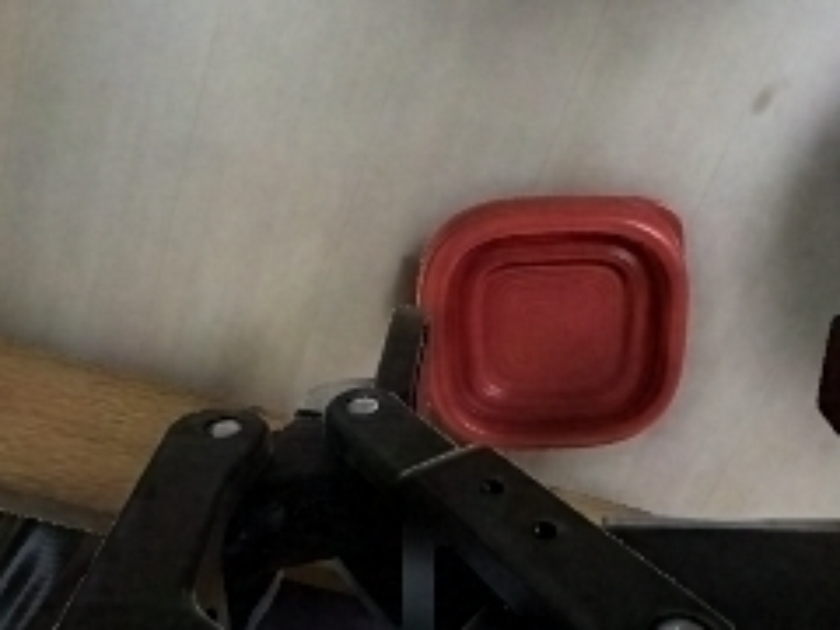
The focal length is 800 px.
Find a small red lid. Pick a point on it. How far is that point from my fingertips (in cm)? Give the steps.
Where the fingertips would meet: at (618, 332), depth: about 17.0 cm
Small red lid: at (540, 362), depth: about 20.7 cm
Ahead = object depth - fingertip depth = 20.7 - 17.0 = 3.7 cm
Right of the fingertips: about -1.2 cm
Down from the fingertips: about 1.1 cm
Straight-line distance = sqrt(ahead^2 + right^2 + down^2) = sqrt(3.7^2 + (-1.2)^2 + 1.1^2) = 4.0 cm
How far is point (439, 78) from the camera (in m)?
0.187
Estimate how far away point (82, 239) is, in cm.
20.0
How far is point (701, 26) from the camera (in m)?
0.183
